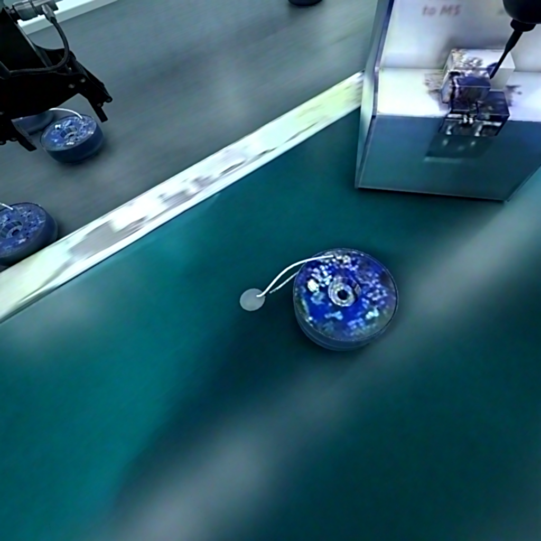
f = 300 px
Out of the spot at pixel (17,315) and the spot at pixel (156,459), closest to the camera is the spot at pixel (156,459).
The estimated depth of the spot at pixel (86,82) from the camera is 26.8 cm.
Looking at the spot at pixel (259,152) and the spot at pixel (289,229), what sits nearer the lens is the spot at pixel (289,229).
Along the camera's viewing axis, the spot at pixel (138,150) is 35.5 cm out.
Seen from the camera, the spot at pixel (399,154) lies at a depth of 24.2 cm.
